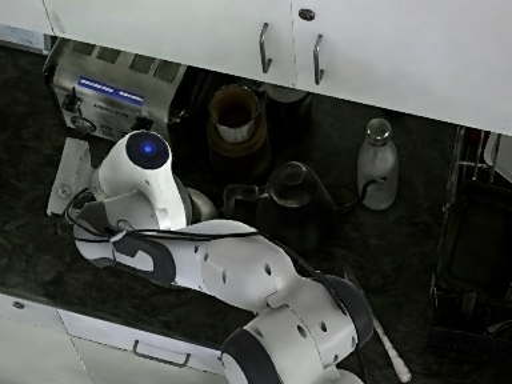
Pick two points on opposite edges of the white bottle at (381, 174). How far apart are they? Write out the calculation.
Physical size ≈ 6.8 cm
Opposite edges: (357, 174), (397, 174)
Size in pixels = 397 − 357 = 40 px
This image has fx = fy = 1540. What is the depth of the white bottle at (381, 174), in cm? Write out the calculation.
Distance = focal length × physical size ÷ size in pixels = 1540 × 6.8 ÷ 40 = 261.8 cm
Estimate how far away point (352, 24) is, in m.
2.157
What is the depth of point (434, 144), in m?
2.816
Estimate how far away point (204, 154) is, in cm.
286.0
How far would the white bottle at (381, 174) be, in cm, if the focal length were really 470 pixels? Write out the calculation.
Distance = focal length × physical size ÷ size in pixels = 470 × 6.8 ÷ 40 = 79.9 cm
